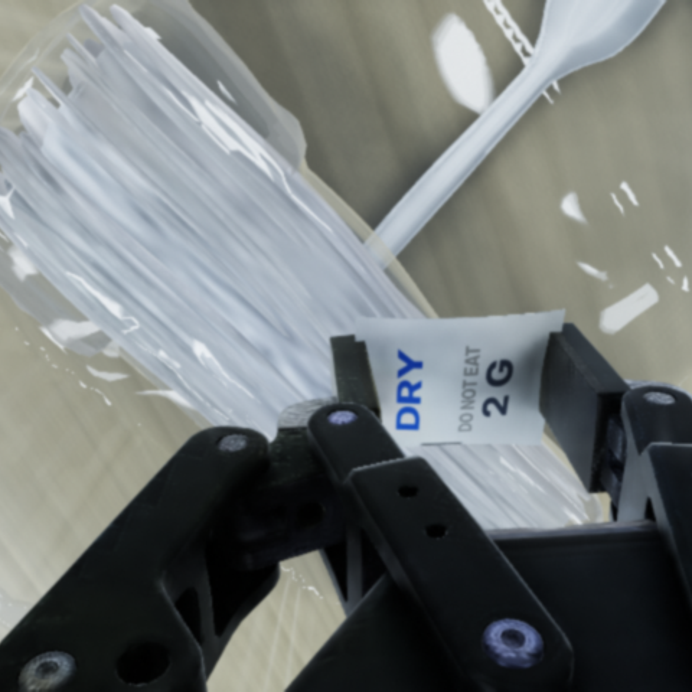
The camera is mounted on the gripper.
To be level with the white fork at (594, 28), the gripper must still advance 5.4 cm.
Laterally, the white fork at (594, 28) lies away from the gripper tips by 4.4 cm right.
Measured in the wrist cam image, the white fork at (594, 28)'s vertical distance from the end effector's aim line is 7.3 cm up.
